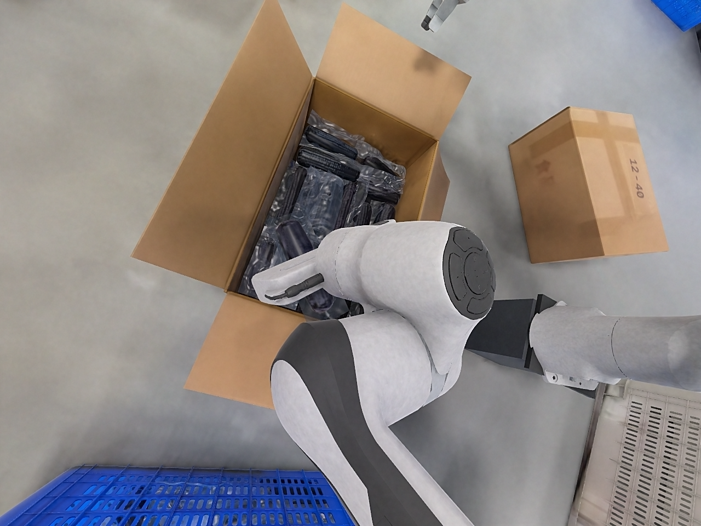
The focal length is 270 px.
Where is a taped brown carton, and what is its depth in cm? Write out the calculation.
Pixel: (597, 168)
Edge pixels: (570, 106), (600, 258)
Span in pixels = sqrt((600 - 570)^2 + (258 - 106)^2) = 155 px
Physical span: about 43.2 cm
Depth = focal length * physical span / span in pixels = 270 * 43.2 / 155 = 75.3 cm
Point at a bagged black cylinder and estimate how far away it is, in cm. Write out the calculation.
Pixel: (342, 162)
Edge pixels: (298, 149), (356, 179)
Span in pixels = sqrt((356 - 298)^2 + (179 - 149)^2) = 65 px
Physical span: about 14.6 cm
Depth = focal length * physical span / span in pixels = 270 * 14.6 / 65 = 60.6 cm
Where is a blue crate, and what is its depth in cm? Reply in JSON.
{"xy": [76, 493], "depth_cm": 40.2}
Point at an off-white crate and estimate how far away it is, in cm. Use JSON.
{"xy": [599, 457], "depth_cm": 81.2}
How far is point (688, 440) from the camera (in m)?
0.703
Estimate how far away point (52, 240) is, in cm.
51.9
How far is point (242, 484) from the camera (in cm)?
49.6
